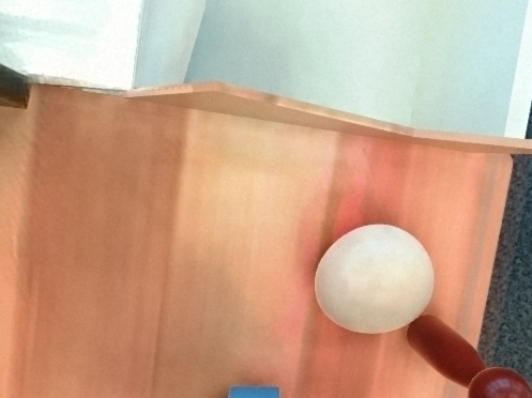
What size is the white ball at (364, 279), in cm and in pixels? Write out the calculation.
Actual size: about 4.0 cm
Edge pixels: (314, 279), (433, 279)
Size in the image = 433 - 314 = 119 px
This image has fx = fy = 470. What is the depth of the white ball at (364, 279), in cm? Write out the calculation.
Distance = focal length * actual size / size in the image = 470 * 4.0 / 119 = 15.8 cm
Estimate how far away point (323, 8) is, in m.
0.30
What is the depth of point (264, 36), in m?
0.30
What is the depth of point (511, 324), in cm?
73.9
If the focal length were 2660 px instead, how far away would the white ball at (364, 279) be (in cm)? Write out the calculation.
Distance = focal length * actual size / size in the image = 2660 * 4.0 / 119 = 89.4 cm
